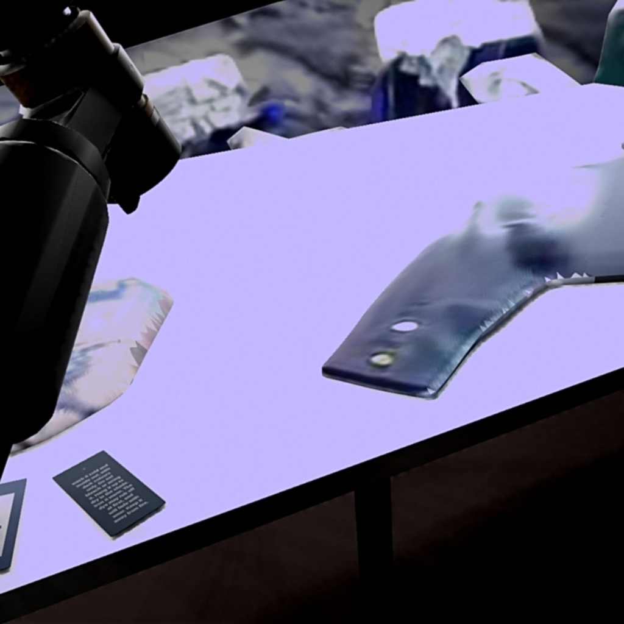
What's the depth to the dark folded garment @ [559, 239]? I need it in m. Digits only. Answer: 1.069
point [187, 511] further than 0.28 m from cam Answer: Yes
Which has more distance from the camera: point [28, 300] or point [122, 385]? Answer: point [122, 385]
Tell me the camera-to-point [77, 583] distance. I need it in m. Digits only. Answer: 0.581
